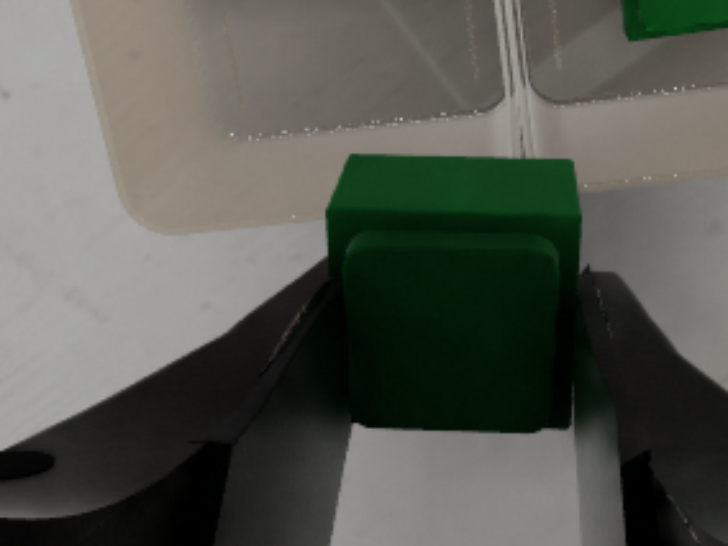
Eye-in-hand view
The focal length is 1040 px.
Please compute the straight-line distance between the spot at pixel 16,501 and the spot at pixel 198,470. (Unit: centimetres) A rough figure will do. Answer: A straight line from the spot at pixel 16,501 to the spot at pixel 198,470 would be 2 cm long.
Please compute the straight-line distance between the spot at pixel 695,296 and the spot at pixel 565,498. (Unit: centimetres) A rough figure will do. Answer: A straight line from the spot at pixel 695,296 to the spot at pixel 565,498 would be 7 cm long.
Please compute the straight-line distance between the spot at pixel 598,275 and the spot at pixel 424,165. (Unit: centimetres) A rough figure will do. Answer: A straight line from the spot at pixel 598,275 to the spot at pixel 424,165 would be 3 cm long.
